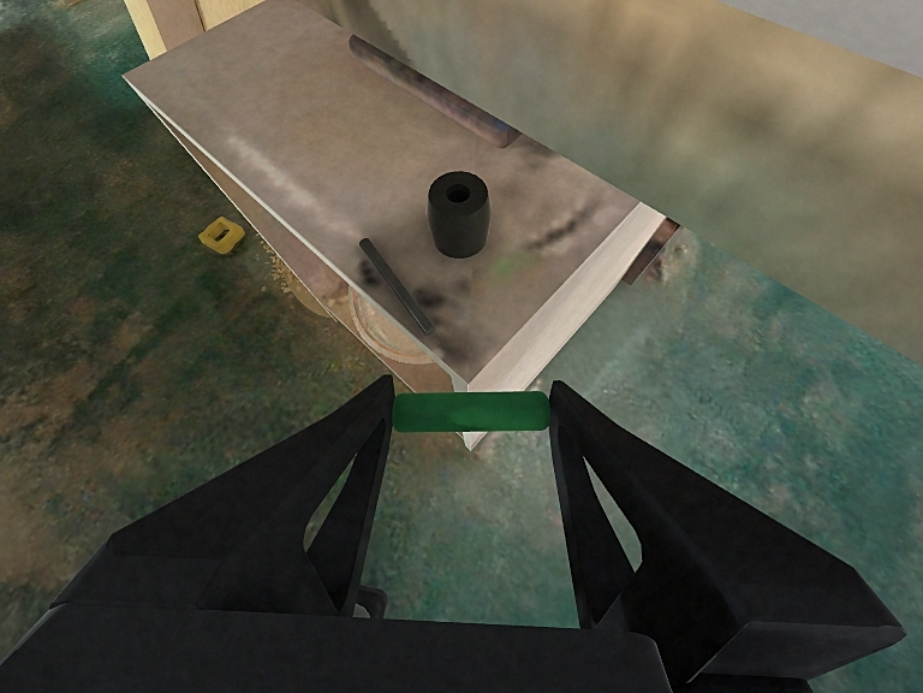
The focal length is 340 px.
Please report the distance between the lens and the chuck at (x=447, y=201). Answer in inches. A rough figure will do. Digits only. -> 10
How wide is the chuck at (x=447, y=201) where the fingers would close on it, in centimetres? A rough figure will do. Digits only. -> 5
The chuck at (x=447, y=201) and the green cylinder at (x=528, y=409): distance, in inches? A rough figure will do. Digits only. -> 7
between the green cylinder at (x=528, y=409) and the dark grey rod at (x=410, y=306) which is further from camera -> dark grey rod
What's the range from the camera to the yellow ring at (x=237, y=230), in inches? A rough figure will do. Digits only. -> 42
